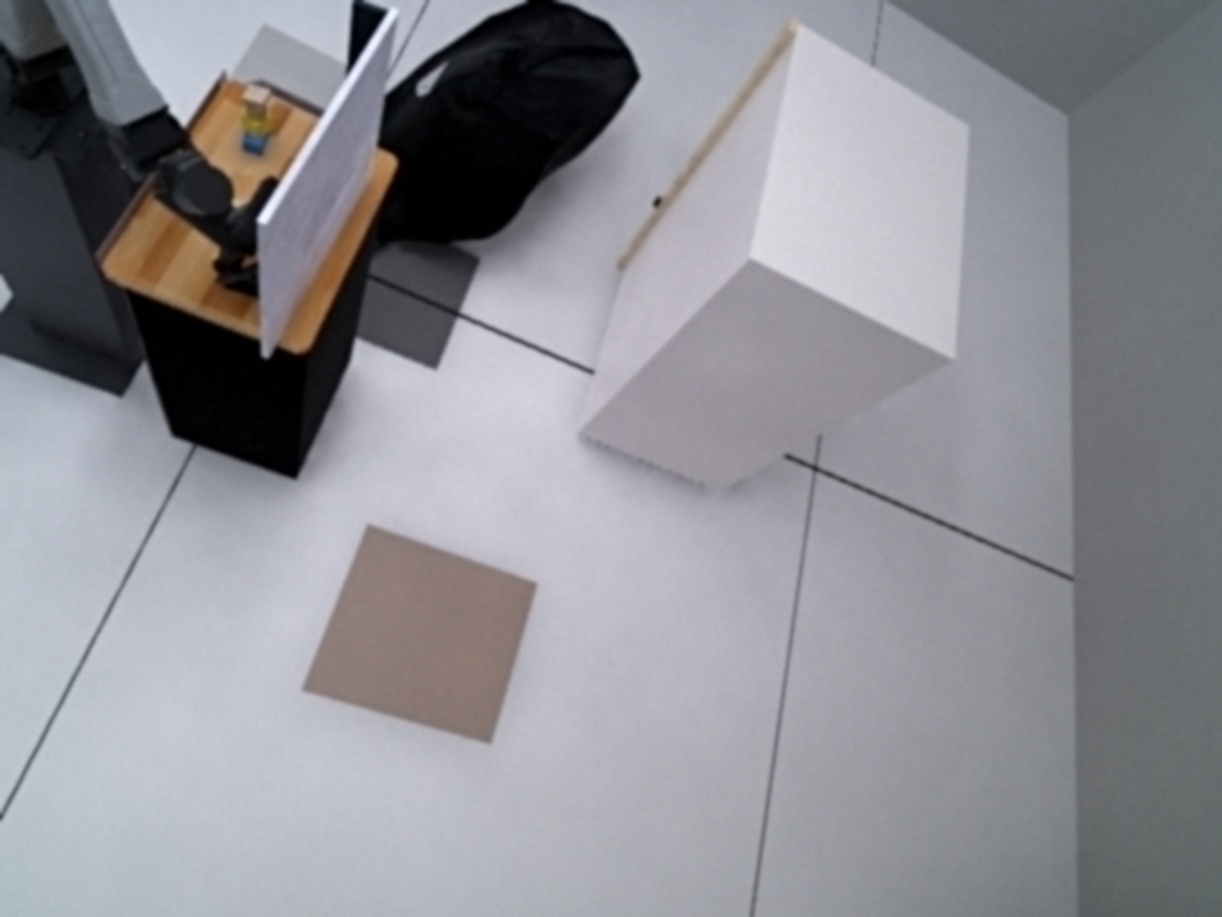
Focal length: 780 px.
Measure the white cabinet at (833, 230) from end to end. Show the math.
True size: about 103.6 cm
Opposite edges: (682, 475), (918, 95)
Apparent size = sqrt((918 - 682)^2 + (475 - 95)^2) = 447 px
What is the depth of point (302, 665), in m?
1.708
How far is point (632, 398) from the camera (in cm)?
185.7
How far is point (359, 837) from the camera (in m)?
1.647
